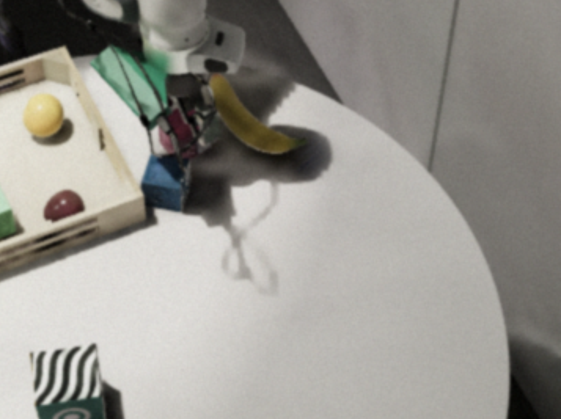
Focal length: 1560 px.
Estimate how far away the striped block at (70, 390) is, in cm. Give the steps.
True span ≈ 7.9 cm
Edge pixels: (34, 395), (101, 386)
Span in the image = √((101 − 34)² + (395 − 386)²) = 68 px
Depth = focal length × true span / span in the image = 1560 × 7.9 / 68 = 181.2 cm
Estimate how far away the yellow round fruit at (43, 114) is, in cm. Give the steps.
True span ≈ 5.7 cm
Edge pixels: (43, 94), (43, 136)
Span in the image = 136 − 94 = 42 px
Depth = focal length × true span / span in the image = 1560 × 5.7 / 42 = 211.7 cm
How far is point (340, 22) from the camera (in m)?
3.083
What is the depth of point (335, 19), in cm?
310.3
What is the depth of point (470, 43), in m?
2.542
